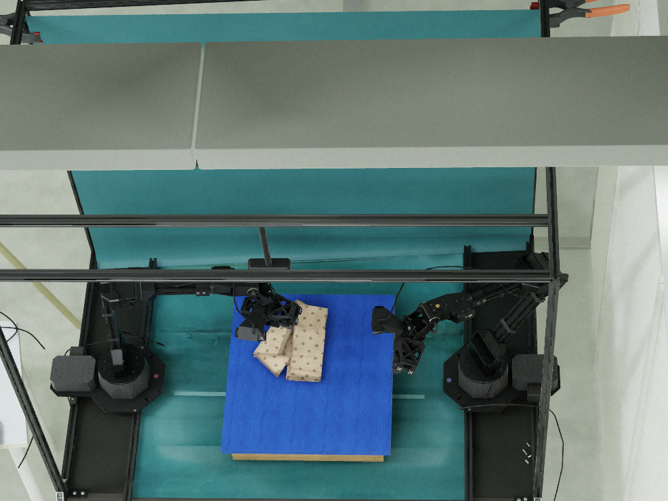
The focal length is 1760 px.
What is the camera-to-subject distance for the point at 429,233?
4.71 metres

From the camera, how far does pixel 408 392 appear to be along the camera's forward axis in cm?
458.3

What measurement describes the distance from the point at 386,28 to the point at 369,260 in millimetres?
948

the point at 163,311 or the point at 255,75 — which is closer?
the point at 255,75

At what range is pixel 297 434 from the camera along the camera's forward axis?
4.42 m

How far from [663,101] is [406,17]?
5.321 ft

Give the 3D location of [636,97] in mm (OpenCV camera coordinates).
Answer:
(423, -214, 2462)

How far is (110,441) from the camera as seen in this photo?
4.55 m

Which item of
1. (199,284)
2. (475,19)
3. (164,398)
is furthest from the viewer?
(164,398)

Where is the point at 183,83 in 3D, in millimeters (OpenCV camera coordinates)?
(-217, -240, 2526)

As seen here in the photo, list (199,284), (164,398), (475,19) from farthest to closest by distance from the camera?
(164,398) > (199,284) > (475,19)

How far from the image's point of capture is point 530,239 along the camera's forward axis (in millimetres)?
4820

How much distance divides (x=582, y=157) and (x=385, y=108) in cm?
28.4

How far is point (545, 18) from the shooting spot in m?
3.94

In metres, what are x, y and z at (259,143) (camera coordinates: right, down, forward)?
(-0.105, -0.150, 2.455)

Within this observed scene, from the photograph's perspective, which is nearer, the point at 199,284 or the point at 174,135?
the point at 174,135

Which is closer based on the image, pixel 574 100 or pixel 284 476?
pixel 574 100

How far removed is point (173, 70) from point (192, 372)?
2198 mm

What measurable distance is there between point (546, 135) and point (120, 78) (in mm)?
617

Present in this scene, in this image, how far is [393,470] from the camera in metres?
4.46

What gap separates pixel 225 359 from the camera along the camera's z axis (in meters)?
4.67

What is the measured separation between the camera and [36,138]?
248.4 cm

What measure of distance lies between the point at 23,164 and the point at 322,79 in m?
0.44
